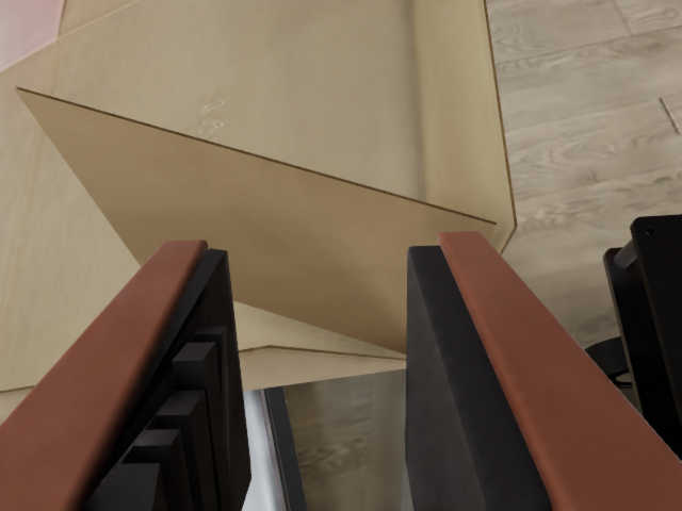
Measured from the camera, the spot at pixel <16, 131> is 27 cm away.
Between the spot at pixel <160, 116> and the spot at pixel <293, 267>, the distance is 13 cm.
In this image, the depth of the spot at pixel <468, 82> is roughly 11 cm.
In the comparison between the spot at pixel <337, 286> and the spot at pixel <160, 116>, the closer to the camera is the spot at pixel <337, 286>.
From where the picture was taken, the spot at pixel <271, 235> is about 11 cm away.
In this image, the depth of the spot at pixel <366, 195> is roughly 9 cm.
